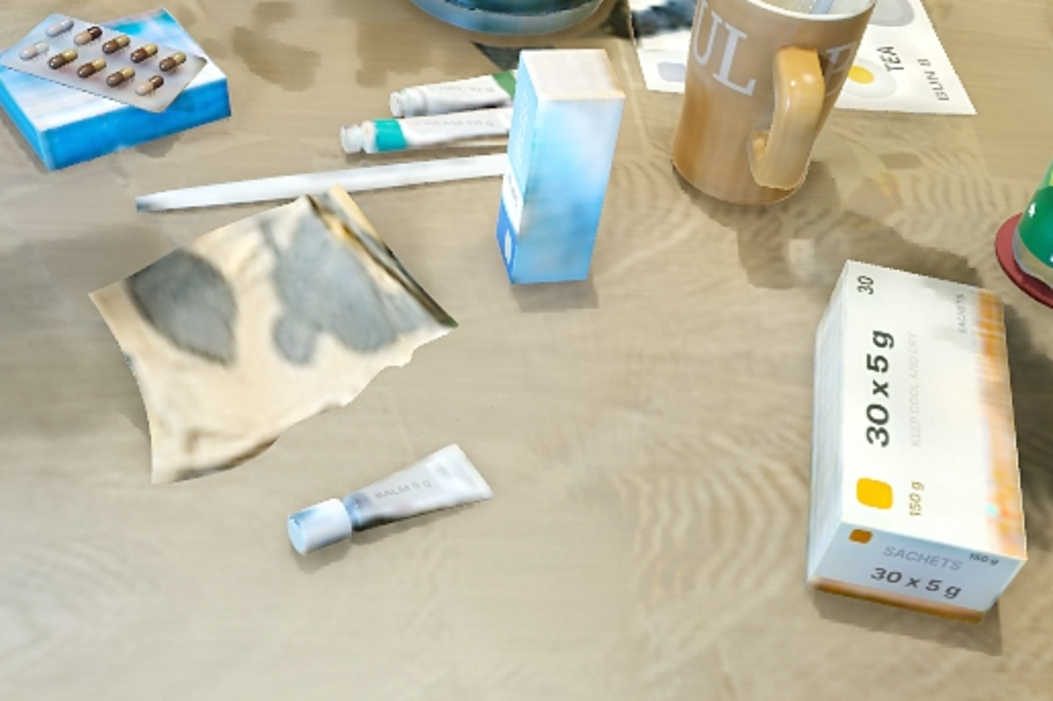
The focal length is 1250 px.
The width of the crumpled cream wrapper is 99 millimeters.
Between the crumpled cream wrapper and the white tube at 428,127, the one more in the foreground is the crumpled cream wrapper.
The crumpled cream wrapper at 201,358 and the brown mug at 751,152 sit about 300 millimeters from each other.
